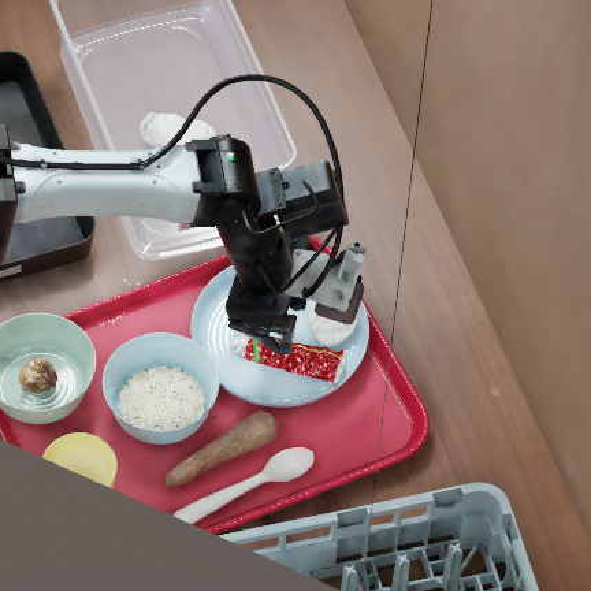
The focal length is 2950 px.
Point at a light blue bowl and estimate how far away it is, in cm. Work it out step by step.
Pixel: (152, 345)
Endpoints: (112, 411), (213, 361)
Apparent size = sqrt((213 - 112)^2 + (411 - 361)^2) = 113 px
Actual size: about 11.6 cm
Depth = focal length * actual size / apparent size = 2950 * 11.6 / 113 = 302.8 cm
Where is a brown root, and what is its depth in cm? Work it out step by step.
Pixel: (203, 460)
Endpoints: (165, 480), (276, 420)
Apparent size = sqrt((276 - 165)^2 + (480 - 420)^2) = 126 px
Actual size: about 12.9 cm
Depth = focal length * actual size / apparent size = 2950 * 12.9 / 126 = 302.0 cm
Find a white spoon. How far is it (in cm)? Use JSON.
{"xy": [285, 461], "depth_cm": 298.9}
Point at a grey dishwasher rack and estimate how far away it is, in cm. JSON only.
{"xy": [467, 519], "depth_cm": 289.0}
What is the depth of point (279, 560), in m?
2.873
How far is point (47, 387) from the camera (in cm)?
302.2
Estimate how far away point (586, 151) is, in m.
2.648
